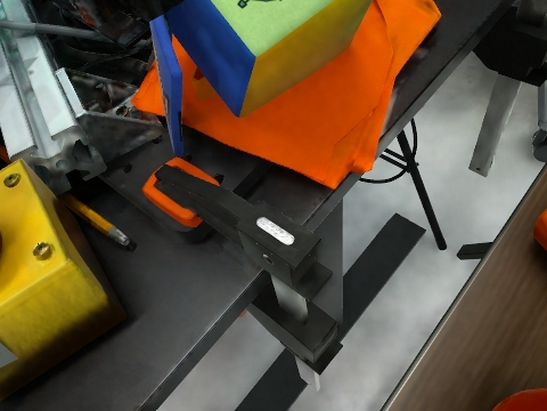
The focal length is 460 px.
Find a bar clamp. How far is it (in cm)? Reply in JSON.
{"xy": [247, 228], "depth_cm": 19.1}
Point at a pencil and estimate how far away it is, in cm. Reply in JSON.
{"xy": [117, 236], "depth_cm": 24.8}
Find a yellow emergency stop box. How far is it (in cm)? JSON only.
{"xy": [22, 272], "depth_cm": 19.0}
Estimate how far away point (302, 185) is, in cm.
25.0
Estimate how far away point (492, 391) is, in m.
0.18
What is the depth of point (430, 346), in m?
0.20
